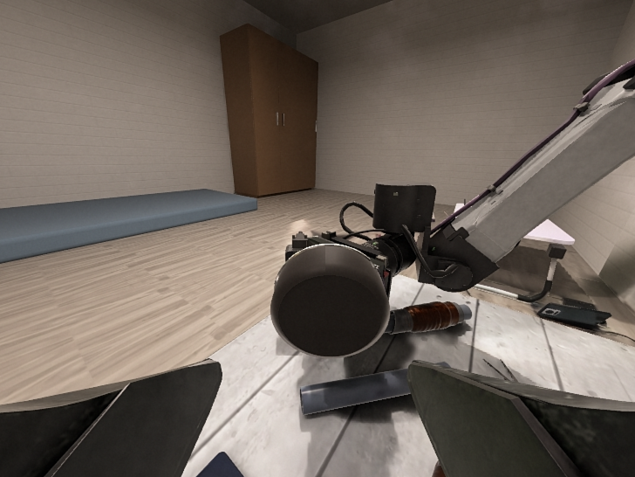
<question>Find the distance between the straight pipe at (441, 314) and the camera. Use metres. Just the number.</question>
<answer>0.328</answer>
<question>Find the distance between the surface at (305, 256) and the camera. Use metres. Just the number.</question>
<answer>0.154</answer>
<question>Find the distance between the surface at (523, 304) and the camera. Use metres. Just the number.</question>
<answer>0.915</answer>
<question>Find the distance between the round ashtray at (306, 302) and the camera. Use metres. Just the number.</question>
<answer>0.146</answer>
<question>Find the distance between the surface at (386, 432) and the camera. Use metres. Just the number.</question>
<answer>0.211</answer>
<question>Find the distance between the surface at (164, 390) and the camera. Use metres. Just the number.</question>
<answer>0.066</answer>
